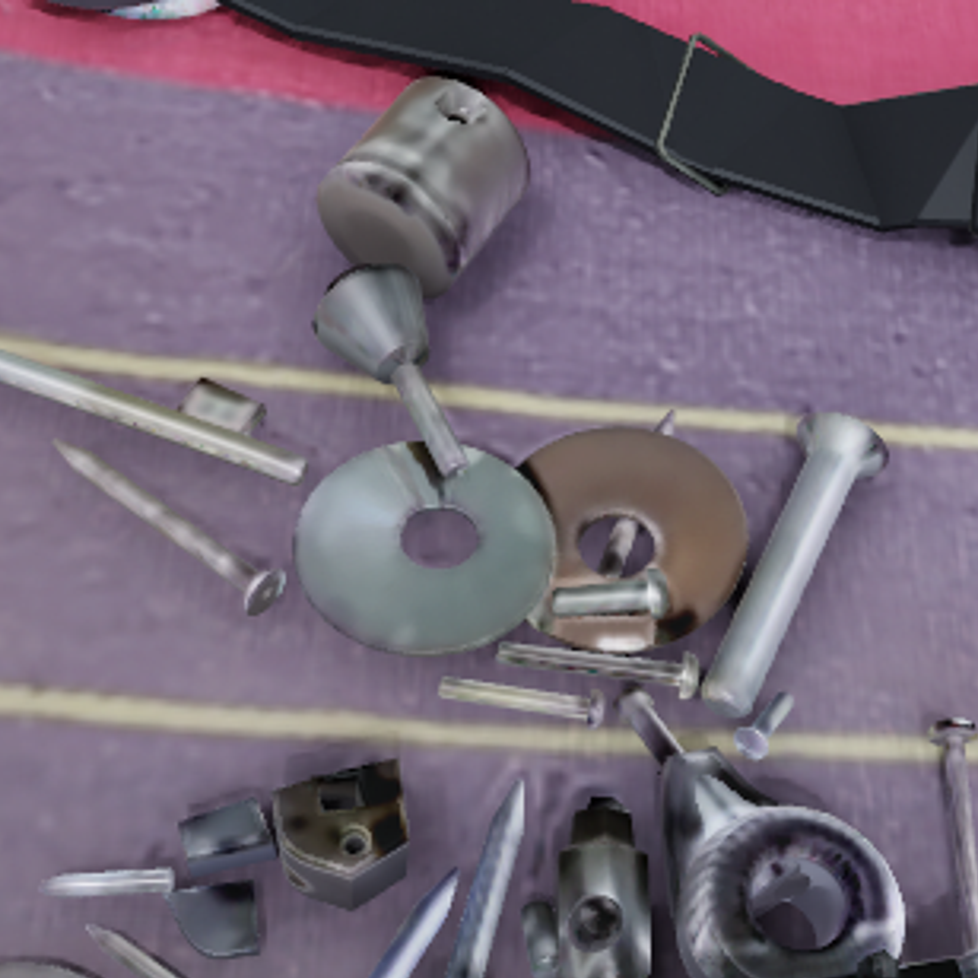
Grasp planning: width of the angular metal fitting at (357, 849), in cm?
Answer: 1.2 cm
which one is more distant the large grey washer at (376, 487) or the angular metal fitting at (357, 849)
Answer: the large grey washer
From this vantage point, how far off is the short metal cylinder at (465, 185), in cm?
Answer: 16.8 cm
